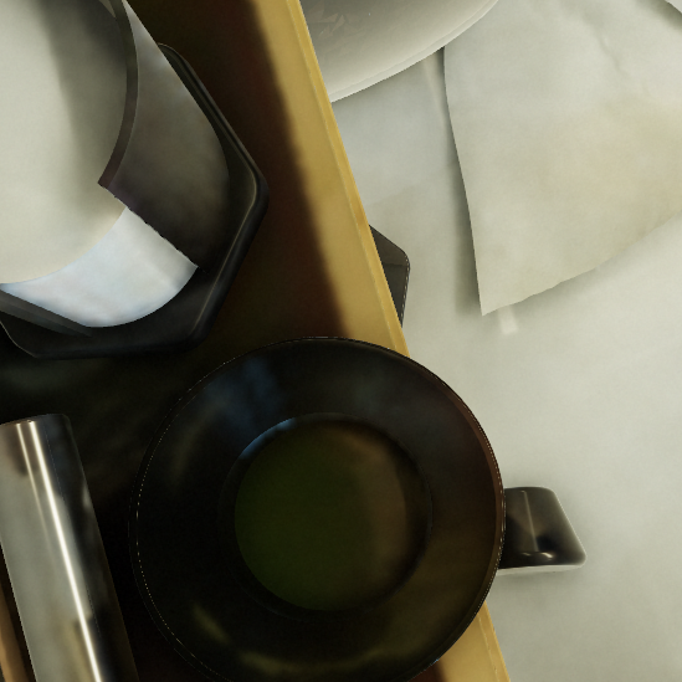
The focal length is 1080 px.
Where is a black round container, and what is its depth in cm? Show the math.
Position in the image: (184, 473)
Edge pixels: (182, 657), (451, 387)
Apparent size = √((451 - 182)² + (657 - 387)²) = 381 px
Actual size ≈ 8.3 cm
Distance = focal length · actual size / apparent size = 1080 · 8.3 / 381 = 23.5 cm
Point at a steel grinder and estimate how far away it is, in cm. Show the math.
Position in the image: (50, 581)
Edge pixels: (11, 583), (106, 558)
Apparent size = √((106 - 11)² + (583 - 558)²) = 98 px
Actual size ≈ 2.2 cm
Distance = focal length · actual size / apparent size = 1080 · 2.2 / 98 = 24.2 cm
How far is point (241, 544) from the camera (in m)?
0.262
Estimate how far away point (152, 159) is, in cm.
19.6
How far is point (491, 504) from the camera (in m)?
0.239
